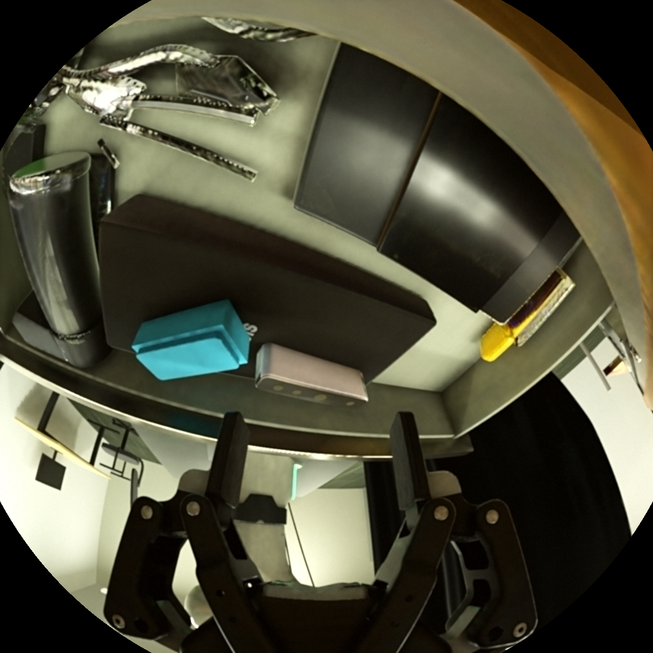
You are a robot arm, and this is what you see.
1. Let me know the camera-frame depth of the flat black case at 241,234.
0.12 m
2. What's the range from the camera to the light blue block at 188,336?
0.12 m
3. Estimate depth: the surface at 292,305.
0.14 m
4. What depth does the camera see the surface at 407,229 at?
0.12 m
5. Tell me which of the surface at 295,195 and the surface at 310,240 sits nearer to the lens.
the surface at 295,195
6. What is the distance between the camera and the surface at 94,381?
0.14 m
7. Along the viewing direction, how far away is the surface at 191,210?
0.12 m
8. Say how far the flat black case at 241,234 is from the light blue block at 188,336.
0.06 m
